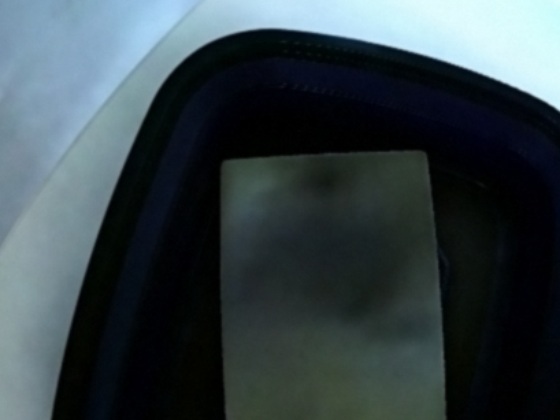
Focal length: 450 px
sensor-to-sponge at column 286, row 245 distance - 135 mm
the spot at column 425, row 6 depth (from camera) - 185 mm
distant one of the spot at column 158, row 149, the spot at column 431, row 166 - The spot at column 431, row 166
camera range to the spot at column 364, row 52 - 130 mm
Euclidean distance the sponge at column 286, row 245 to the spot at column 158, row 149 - 49 mm
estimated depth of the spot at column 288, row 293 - 131 mm
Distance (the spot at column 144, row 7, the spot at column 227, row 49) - 64 mm
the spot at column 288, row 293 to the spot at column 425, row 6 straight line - 147 mm
